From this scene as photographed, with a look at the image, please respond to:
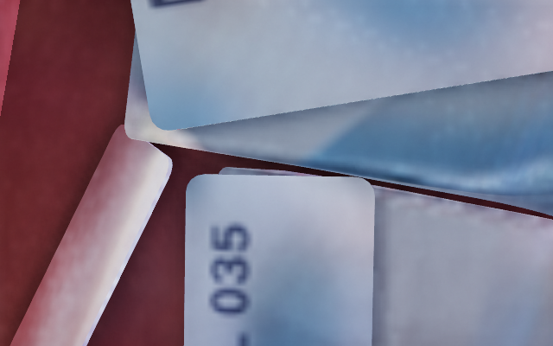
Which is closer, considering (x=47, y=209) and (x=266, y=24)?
(x=266, y=24)

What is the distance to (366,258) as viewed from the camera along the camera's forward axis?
11.5 centimetres

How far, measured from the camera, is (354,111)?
118 mm

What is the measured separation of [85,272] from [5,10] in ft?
0.24

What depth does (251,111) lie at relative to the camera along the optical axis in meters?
0.12

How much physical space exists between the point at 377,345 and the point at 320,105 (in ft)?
0.15

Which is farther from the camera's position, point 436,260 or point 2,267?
point 2,267

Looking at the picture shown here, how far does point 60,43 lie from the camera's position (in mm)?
155

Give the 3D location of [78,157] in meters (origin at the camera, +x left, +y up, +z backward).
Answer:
(0.051, 0.004, -0.155)

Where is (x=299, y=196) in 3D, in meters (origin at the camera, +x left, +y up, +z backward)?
(-0.004, -0.004, -0.116)

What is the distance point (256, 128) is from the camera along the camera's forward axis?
4.68 inches

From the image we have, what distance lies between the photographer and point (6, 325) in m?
0.16

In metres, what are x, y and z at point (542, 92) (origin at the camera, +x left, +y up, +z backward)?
(-0.053, 0.016, -0.122)

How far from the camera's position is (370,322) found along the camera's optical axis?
11.5cm

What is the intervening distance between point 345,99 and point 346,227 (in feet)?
0.08

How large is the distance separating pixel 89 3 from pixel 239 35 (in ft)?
0.19

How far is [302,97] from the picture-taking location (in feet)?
0.38

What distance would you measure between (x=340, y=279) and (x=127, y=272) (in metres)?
0.06

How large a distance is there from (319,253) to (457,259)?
27 mm

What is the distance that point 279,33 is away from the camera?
0.12 m

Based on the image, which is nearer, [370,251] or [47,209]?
[370,251]
